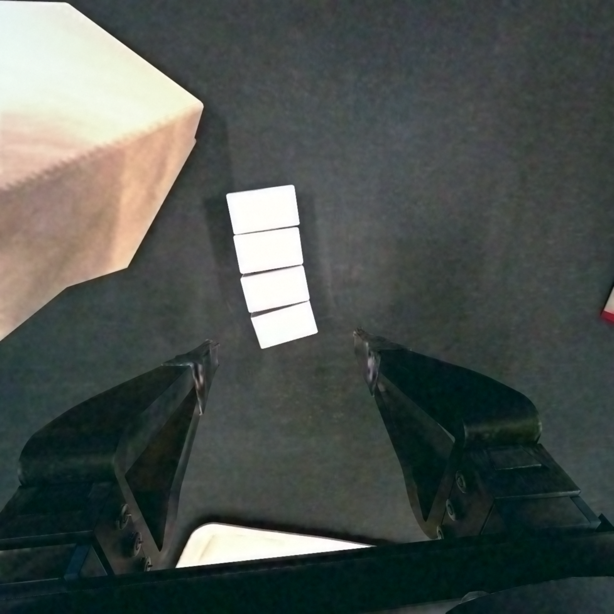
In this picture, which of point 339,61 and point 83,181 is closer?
point 83,181

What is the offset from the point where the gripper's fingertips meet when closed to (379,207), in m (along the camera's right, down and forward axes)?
(0.059, -0.084, 0.069)

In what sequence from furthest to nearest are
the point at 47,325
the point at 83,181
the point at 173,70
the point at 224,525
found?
the point at 224,525, the point at 47,325, the point at 173,70, the point at 83,181

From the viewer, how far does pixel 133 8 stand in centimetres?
17.1

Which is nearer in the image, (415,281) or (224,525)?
(415,281)

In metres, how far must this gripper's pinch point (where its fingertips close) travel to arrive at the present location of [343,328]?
0.10

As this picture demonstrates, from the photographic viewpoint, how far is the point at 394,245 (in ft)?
0.74

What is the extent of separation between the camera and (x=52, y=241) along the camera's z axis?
0.11 m

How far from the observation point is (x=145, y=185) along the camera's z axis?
0.511 feet

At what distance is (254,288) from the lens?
0.18m

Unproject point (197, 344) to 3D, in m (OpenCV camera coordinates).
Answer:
(-0.078, 0.027, 0.226)

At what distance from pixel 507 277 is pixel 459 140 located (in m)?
0.11

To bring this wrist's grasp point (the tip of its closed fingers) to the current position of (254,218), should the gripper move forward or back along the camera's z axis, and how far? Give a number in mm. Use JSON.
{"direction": "forward", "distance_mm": 25}

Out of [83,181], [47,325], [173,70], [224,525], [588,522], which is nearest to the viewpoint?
[588,522]

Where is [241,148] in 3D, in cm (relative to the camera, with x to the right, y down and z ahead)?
(-4.1, -9.8, 19.6)

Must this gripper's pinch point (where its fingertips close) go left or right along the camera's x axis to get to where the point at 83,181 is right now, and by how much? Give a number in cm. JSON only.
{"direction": "left", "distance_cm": 6.8}

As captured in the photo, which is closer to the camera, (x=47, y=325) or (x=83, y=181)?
(x=83, y=181)

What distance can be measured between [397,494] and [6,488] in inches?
12.32

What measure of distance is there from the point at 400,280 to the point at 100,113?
193mm

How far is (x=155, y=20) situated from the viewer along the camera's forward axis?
0.17 m

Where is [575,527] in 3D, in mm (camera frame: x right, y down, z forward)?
(52, 43, 62)

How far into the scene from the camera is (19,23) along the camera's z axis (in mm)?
122

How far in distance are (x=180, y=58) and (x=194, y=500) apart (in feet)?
1.02

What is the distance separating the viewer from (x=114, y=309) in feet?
0.70

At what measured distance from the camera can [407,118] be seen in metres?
0.20

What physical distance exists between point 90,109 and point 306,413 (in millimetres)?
223

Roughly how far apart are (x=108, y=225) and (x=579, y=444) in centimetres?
41.8
